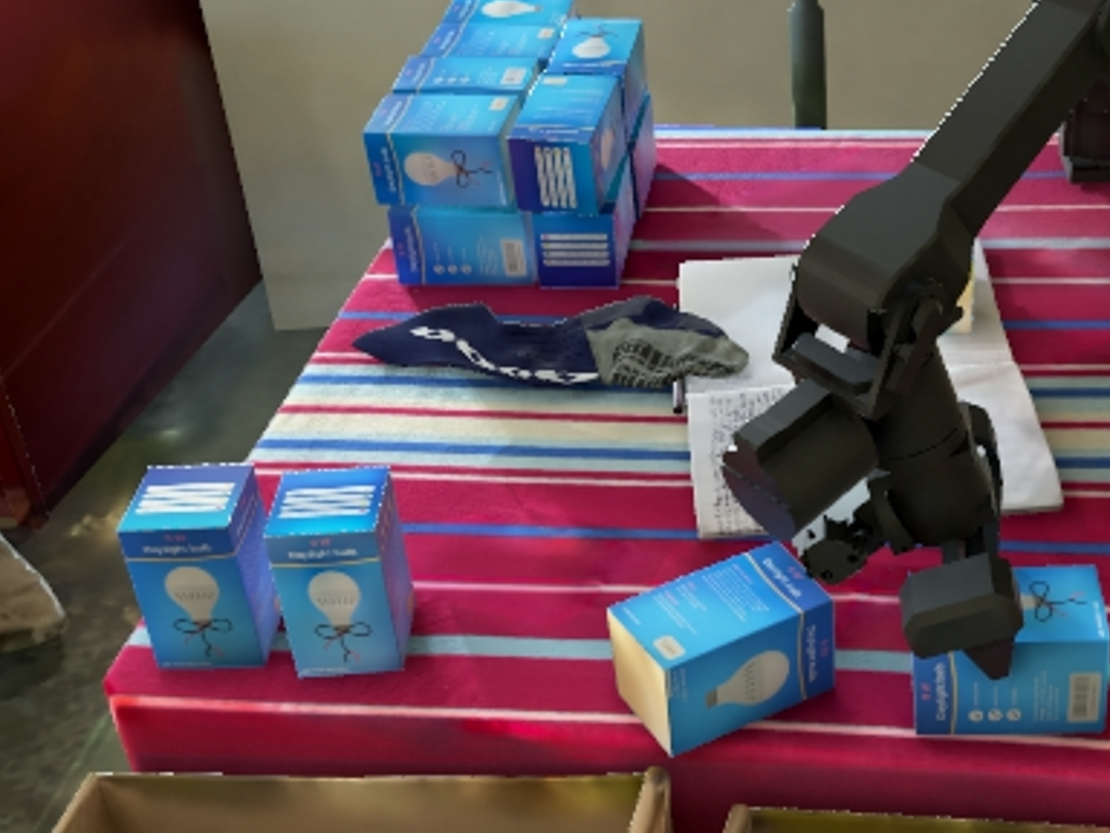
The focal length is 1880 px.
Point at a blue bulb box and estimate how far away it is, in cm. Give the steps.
Location: (732, 623)
Edge pixels: (618, 691), (832, 600)
Size in the image = sqrt((832 - 618)^2 + (691 - 600)^2) = 233 px
Actual size: about 14.3 cm
Depth = focal length * actual size / size in the image = 1880 * 14.3 / 233 = 115.4 cm
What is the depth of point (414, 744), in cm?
115.1
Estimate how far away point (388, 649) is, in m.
1.165
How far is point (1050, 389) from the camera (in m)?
1.388
